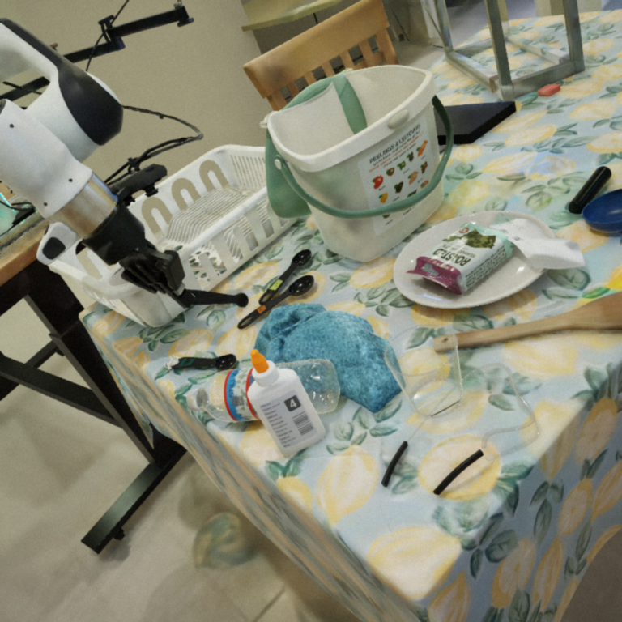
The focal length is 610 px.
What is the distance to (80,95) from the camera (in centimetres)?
79.5

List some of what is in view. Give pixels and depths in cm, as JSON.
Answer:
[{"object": "chair", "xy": [277, 72], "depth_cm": 147.7}, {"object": "white napkin", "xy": [537, 244], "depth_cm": 79.1}, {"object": "white glue bottle", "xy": [296, 406], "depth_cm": 67.6}, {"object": "white bin", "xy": [372, 150], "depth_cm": 87.2}, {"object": "wooden server", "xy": [589, 313], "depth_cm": 69.8}, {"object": "medium black measuring spoon", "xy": [305, 253], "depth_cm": 105.2}]

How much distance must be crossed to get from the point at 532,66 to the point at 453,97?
0.604 ft

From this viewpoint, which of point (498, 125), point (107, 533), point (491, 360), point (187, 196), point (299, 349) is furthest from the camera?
point (107, 533)

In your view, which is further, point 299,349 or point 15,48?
point 15,48

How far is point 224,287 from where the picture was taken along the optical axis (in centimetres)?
108.0

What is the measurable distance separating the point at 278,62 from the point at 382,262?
0.760 metres

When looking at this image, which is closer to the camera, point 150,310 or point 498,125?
point 150,310

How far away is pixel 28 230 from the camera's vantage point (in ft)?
4.738

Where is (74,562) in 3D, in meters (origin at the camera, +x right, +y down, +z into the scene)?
(-0.664, 0.705, 1.719)

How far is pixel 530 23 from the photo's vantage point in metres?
1.587

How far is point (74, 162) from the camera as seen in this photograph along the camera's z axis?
30.60 inches

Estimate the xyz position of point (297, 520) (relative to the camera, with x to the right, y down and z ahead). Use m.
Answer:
(-0.016, 0.251, 0.733)

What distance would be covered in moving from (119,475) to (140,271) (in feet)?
4.136

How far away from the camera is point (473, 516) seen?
1.871ft

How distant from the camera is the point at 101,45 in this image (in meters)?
1.464

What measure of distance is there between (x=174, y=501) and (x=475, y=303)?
1.292 meters

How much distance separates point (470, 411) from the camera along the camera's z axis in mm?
668
